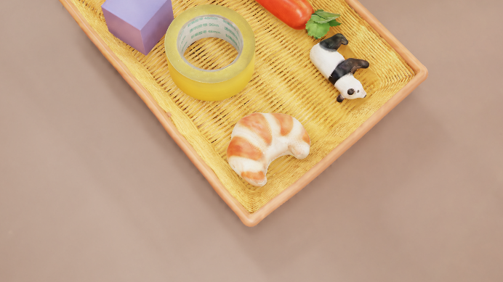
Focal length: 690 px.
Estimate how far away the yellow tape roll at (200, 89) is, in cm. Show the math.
Real size ≈ 12.1 cm
Opposite edges: (209, 4), (209, 101)
Size in pixels = 101 − 4 = 97 px
Depth = focal length × real size ÷ size in pixels = 690 × 12.1 ÷ 97 = 86.1 cm
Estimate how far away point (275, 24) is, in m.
0.907
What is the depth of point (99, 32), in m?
0.842
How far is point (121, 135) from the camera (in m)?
0.851
